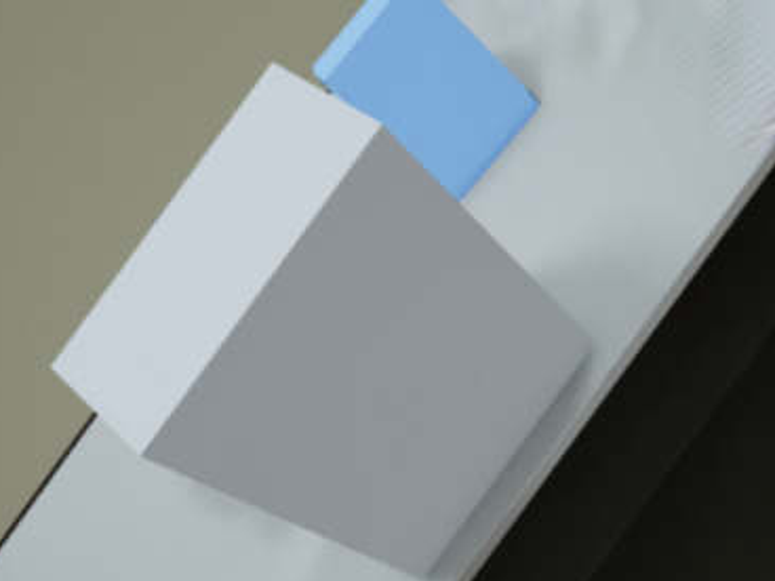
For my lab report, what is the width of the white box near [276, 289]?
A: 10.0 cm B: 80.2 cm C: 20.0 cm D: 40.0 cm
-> C
